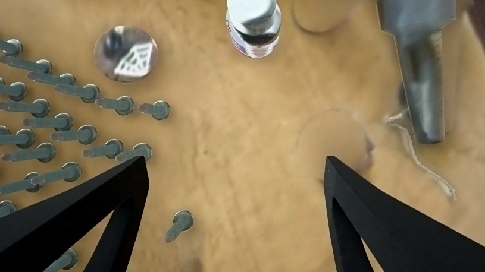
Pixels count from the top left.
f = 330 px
forward gap from the jaw tips along the gripper's axis to the point at (266, 44): 4 inches
axial distance tip to the screw at (85, 135): 4 inches
the screw at (85, 135) L-R distance from jaws: left: 4 inches
